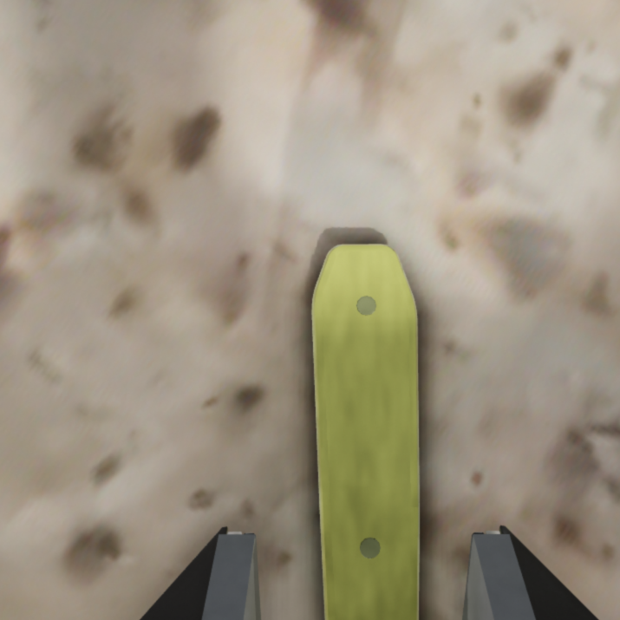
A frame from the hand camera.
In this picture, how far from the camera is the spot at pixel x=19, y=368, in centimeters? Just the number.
16
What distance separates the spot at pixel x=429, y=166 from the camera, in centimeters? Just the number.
16
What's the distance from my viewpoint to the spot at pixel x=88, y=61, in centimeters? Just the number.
16
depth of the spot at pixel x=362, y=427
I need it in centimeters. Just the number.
14
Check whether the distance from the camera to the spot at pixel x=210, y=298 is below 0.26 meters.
Yes
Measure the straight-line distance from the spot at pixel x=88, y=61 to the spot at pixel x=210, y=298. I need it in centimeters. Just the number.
6
